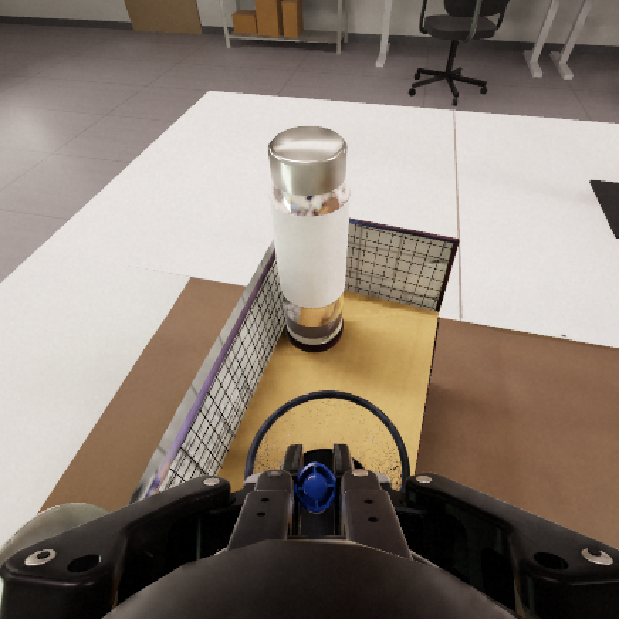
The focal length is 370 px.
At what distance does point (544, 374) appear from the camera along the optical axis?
1.701ft

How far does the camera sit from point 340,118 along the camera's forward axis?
1027 millimetres

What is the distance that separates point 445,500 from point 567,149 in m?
1.102

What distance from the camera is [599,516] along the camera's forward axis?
415mm

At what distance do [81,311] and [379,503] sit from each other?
25.81 inches

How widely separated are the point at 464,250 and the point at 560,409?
31.2 cm

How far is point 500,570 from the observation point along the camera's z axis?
0.334ft

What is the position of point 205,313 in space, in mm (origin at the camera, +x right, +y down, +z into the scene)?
(-168, -4, 605)

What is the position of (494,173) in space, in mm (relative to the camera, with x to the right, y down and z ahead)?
(439, -332, 830)

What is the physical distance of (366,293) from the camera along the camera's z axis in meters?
0.420

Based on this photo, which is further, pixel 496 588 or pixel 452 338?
pixel 452 338

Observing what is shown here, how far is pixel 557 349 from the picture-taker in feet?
1.774

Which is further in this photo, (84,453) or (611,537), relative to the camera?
(84,453)

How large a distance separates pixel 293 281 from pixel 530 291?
1.645 ft

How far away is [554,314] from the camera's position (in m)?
0.581

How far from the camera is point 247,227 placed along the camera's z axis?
2.416 feet

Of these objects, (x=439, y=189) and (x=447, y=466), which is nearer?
(x=447, y=466)
